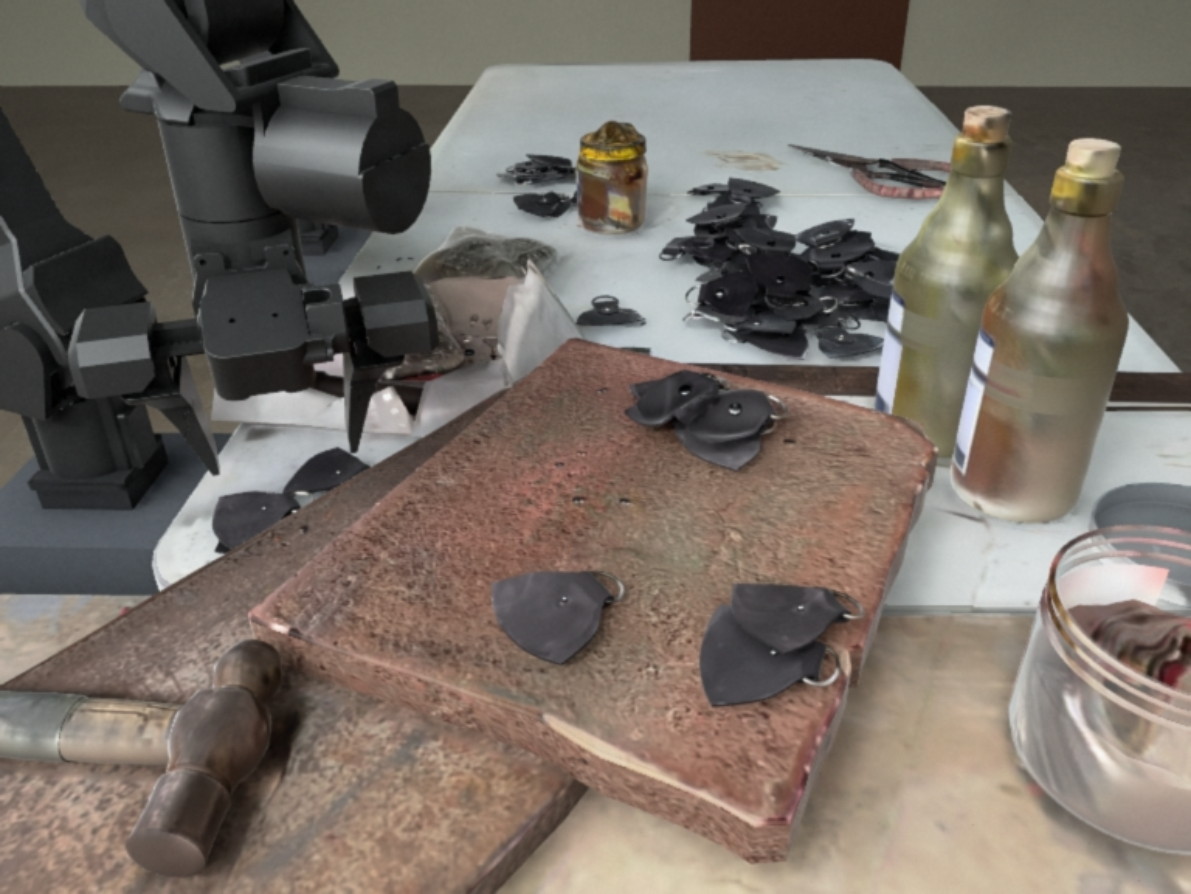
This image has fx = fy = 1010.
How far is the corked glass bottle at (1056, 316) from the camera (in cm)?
59.7
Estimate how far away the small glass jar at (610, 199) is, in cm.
105.1
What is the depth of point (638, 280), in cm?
98.2
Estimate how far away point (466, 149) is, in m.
1.386
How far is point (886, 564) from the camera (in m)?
0.514
